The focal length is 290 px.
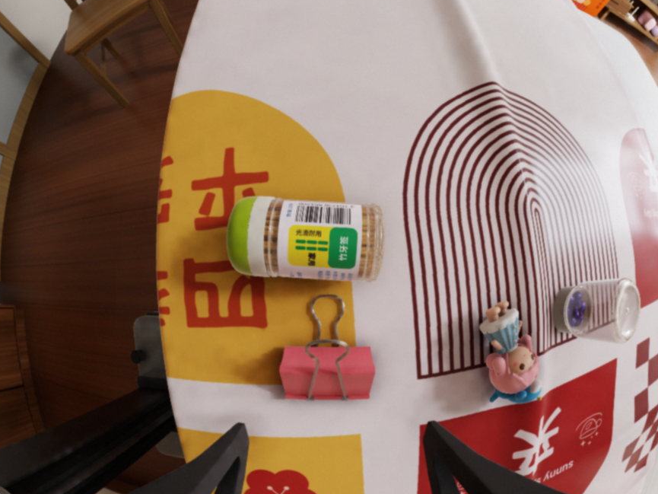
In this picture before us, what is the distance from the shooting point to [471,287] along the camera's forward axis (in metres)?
0.173

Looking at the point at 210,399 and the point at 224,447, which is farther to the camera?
the point at 210,399

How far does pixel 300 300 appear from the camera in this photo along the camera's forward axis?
17.2 cm

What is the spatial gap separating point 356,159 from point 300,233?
78 mm

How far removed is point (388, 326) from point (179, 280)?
13.6 cm

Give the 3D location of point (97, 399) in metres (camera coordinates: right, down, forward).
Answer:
(-0.975, 0.664, 0.843)

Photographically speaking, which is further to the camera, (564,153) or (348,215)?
(564,153)

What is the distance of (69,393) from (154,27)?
6.338 ft

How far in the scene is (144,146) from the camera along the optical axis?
98.8 cm

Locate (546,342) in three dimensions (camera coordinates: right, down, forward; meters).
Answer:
(0.155, 0.070, 0.160)

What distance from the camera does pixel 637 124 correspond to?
7.73 inches

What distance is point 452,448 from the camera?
7.7cm

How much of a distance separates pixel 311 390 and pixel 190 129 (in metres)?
0.194

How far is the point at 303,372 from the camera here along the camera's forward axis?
5.59 inches

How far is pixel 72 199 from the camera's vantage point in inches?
37.73

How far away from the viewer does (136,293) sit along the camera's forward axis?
90.9cm

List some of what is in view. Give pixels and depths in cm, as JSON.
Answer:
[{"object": "clear jar", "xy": [589, 307], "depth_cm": 12.8}, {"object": "toothpick jar", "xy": [329, 249], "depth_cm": 13.4}, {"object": "jar lid", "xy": [251, 236], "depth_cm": 13.3}, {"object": "pink binder clip", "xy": [341, 374], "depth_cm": 14.2}]

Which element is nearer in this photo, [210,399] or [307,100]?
[210,399]
